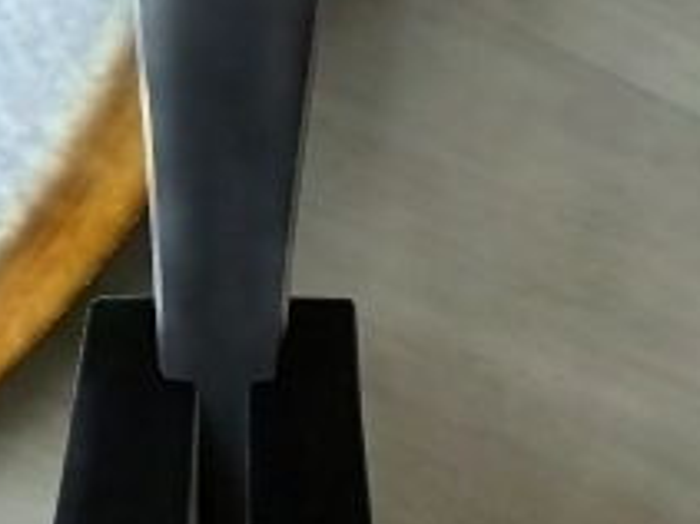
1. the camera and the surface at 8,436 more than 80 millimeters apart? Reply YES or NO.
YES
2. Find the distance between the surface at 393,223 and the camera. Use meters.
0.18 meters
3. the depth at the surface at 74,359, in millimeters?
190 millimeters
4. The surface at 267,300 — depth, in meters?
0.11 meters
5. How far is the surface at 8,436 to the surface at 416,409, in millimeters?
42 millimeters
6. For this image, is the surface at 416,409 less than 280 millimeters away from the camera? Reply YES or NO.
YES
